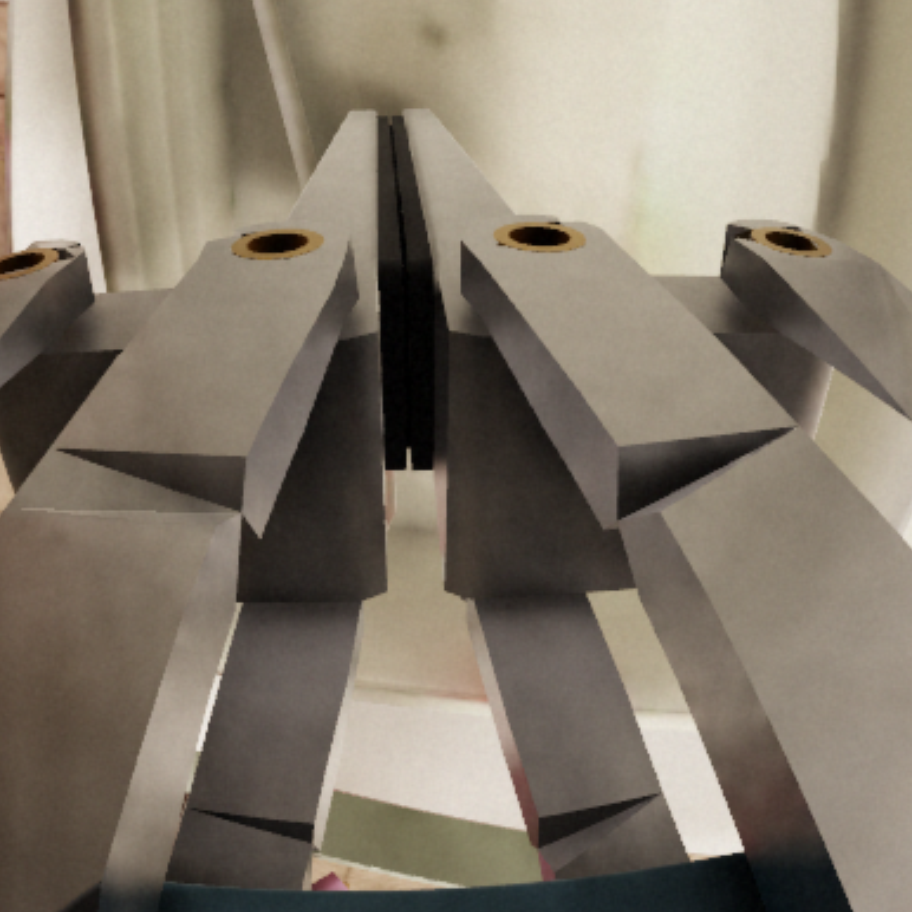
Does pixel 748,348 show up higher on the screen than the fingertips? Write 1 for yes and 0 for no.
0
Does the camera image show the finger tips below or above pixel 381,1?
Below
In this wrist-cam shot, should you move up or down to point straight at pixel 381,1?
Up
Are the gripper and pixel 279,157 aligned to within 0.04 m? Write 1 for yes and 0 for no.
1
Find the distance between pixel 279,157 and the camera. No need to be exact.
0.14 m
